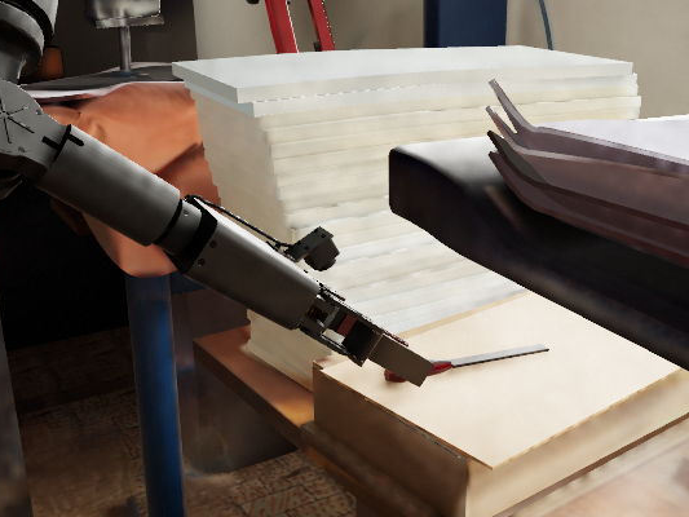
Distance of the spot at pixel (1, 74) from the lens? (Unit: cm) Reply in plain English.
58.1 centimeters, roughly.

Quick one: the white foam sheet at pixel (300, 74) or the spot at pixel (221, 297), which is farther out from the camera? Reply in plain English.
The spot at pixel (221, 297), I'd say.

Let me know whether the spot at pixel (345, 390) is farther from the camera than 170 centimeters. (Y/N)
N

